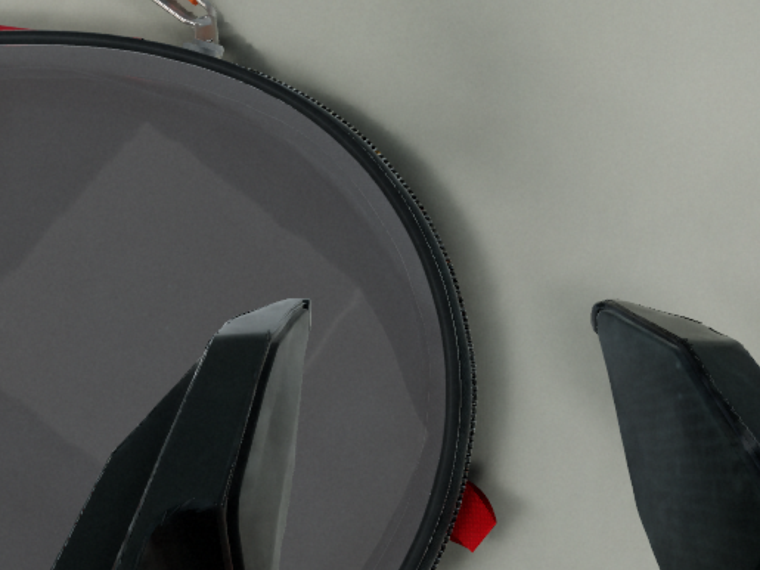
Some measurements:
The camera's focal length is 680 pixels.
Q: How far does pixel (x=540, y=554) sit from the gripper fingertips?
(A) 23 millimeters
(B) 47 millimeters
(C) 98 millimeters
A: C
Q: you're the gripper. is pixel (x=413, y=108) less than 43 millimeters from your fingertips?
(A) No
(B) Yes
A: A
Q: Along the gripper's pointing direction, how far is the fingertip plane from pixel (x=503, y=383)?
(A) 91 millimeters
(B) 54 millimeters
(C) 19 millimeters
(D) 32 millimeters
A: B
Q: I need to line up with pixel (x=503, y=383). How far sideways?
(A) right 20 millimeters
(B) left 20 millimeters
A: A
